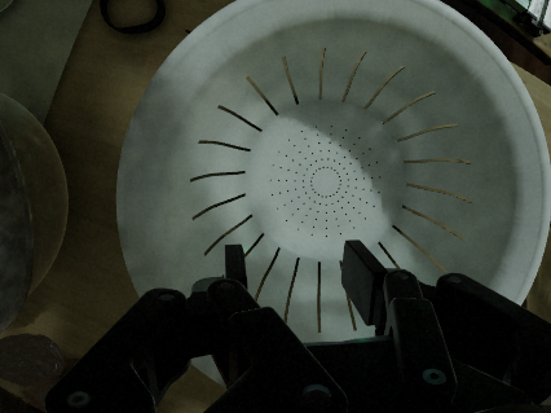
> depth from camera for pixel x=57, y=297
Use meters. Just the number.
0.401
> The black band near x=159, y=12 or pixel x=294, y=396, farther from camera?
black band near x=159, y=12
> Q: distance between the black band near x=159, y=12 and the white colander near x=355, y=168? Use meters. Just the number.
0.230
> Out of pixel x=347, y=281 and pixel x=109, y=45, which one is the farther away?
pixel x=109, y=45
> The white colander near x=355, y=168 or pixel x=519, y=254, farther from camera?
white colander near x=355, y=168
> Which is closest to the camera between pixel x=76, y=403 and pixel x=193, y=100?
pixel x=76, y=403
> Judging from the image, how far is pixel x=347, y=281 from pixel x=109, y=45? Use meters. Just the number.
0.323
